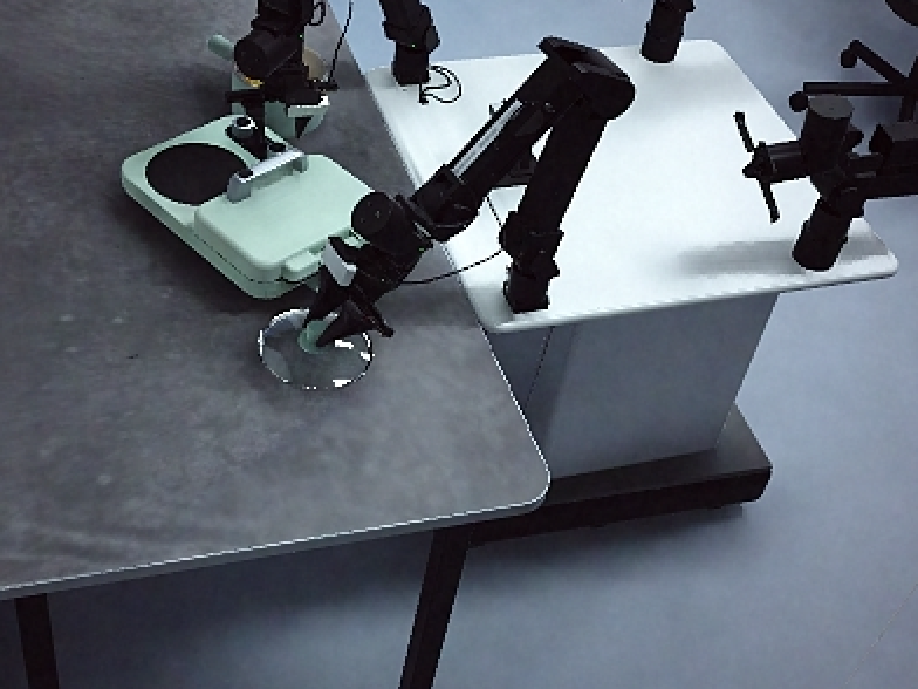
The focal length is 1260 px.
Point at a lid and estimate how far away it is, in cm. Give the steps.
Pixel: (333, 369)
Edges: (258, 349), (371, 349)
Span in pixels = 371 - 258 = 113 px
Actual span ≈ 15.6 cm
Distance = focal length · actual span / span in pixels = 1260 · 15.6 / 113 = 173.9 cm
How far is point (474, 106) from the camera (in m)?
2.23
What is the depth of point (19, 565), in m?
1.46
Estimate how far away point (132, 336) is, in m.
1.74
